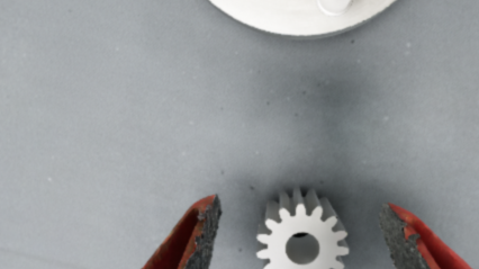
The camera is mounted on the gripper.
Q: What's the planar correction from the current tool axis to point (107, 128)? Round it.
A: About 10 cm left and 2 cm up.
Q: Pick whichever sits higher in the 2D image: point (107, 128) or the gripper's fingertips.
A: In the 2D image, point (107, 128) appears higher than the gripper's fingertips.
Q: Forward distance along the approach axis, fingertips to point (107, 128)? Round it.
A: Around 4 cm to go.
